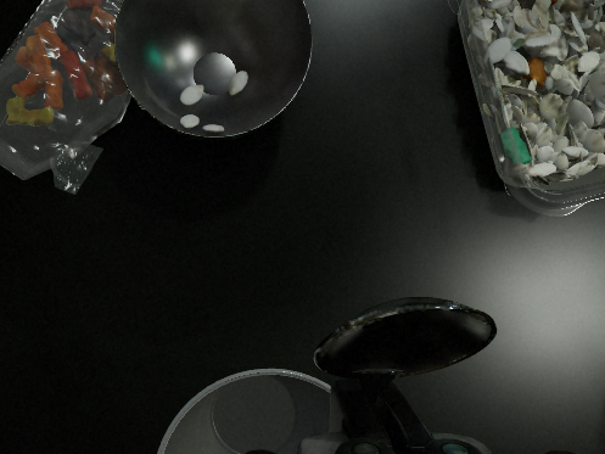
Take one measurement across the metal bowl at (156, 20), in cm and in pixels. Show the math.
True span ≈ 12.3 cm
Edges: (115, 59), (310, 59)
Span in the image = 310 - 115 = 195 px
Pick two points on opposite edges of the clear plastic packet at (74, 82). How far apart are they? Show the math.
True span ≈ 8.8 cm
Edges: (12, 42), (124, 115)
Span in the image = √((124 - 12)² + (115 - 42)²) = 134 px
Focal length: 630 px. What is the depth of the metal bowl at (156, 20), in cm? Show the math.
Depth = focal length × true span / span in the image = 630 × 12.3 / 195 = 39.7 cm
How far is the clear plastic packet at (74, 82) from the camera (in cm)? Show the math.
Depth = focal length × true span / span in the image = 630 × 8.8 / 134 = 41.4 cm
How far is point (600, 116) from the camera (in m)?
0.42
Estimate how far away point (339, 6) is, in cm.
45.0
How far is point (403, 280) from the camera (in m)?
0.44
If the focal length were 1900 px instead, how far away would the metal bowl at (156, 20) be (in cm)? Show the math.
Depth = focal length × true span / span in the image = 1900 × 12.3 / 195 = 119.8 cm
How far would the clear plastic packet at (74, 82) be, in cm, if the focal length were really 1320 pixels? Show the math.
Depth = focal length × true span / span in the image = 1320 × 8.8 / 134 = 86.7 cm
